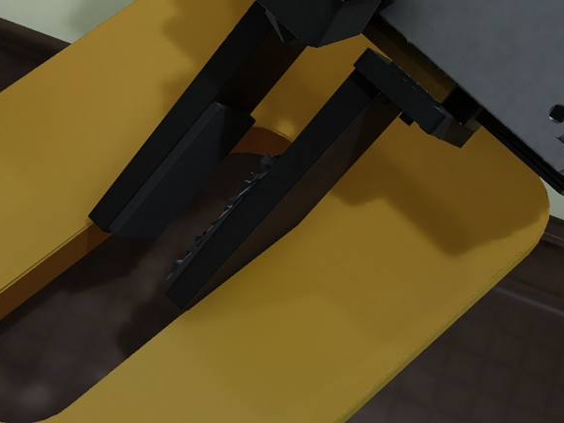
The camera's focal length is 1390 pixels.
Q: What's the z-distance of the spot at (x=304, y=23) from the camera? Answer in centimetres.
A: 32.3
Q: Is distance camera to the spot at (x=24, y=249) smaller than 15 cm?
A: no
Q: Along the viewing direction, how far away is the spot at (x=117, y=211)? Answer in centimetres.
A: 37.4
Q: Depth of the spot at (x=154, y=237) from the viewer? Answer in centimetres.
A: 39.7
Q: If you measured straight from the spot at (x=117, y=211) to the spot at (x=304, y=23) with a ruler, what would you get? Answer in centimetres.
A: 8.3
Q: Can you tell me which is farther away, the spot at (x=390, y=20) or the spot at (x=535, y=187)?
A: spot at (x=535, y=187)
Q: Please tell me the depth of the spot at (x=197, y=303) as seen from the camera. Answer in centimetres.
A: 37.2
